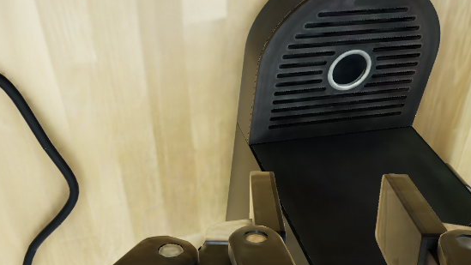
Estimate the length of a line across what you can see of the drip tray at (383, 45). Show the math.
Actual size: about 12.3 cm
Edge pixels: (243, 57), (440, 35)
Size in the image = sqrt((440 - 243)^2 + (57 - 35)^2) = 198 px
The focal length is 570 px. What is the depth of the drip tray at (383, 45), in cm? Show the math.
Distance from the camera = focal length * actual size / size in the image = 570 * 12.3 / 198 = 35.4 cm
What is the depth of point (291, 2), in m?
0.32
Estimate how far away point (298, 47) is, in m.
0.34
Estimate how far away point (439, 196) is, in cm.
34.3
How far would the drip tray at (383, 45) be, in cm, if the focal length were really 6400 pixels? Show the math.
Distance from the camera = focal length * actual size / size in the image = 6400 * 12.3 / 198 = 397.6 cm
